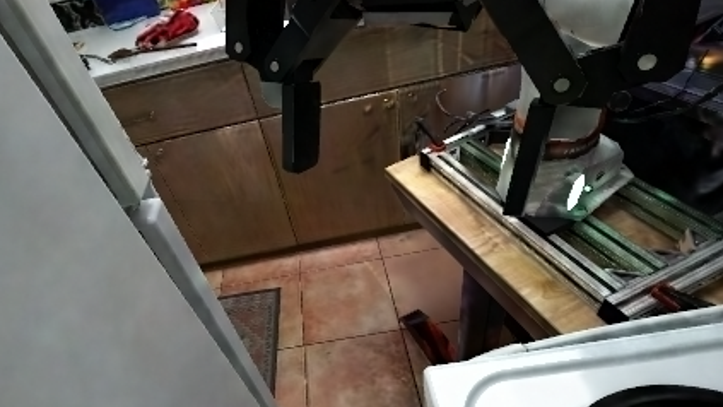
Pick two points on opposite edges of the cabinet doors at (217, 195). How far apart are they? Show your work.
Real size ≈ 40.3 cm
Opposite edges: (179, 208), (276, 177)
Size in pixels = √((276 - 179)² + (208 - 177)²) = 102 px
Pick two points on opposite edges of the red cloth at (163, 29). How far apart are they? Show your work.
Real size ≈ 21.4 cm
Opposite edges: (135, 44), (194, 14)
Size in pixels = √((194 - 135)² + (44 - 14)²) = 66 px
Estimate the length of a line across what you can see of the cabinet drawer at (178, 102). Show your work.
Real size ≈ 19.2 cm
Opposite edges: (172, 73), (186, 133)
Size in pixels = √((186 - 172)² + (133 - 73)²) = 62 px
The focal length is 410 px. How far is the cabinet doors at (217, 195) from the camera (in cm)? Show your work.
Distance = focal length × real size / size in pixels = 410 × 40.3 / 102 = 162.0 cm
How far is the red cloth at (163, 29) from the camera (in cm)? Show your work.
Distance = focal length × real size / size in pixels = 410 × 21.4 / 66 = 132.9 cm
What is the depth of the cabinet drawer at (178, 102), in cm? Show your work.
Distance = focal length × real size / size in pixels = 410 × 19.2 / 62 = 127.0 cm
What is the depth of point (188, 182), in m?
1.50
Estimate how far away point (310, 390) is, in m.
1.34
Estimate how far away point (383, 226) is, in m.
1.71
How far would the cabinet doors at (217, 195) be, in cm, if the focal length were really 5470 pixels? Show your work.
Distance = focal length × real size / size in pixels = 5470 × 40.3 / 102 = 2161.2 cm
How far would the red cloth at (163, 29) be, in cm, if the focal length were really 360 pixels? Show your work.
Distance = focal length × real size / size in pixels = 360 × 21.4 / 66 = 116.7 cm
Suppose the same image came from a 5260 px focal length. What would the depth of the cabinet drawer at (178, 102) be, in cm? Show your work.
Distance = focal length × real size / size in pixels = 5260 × 19.2 / 62 = 1628.9 cm
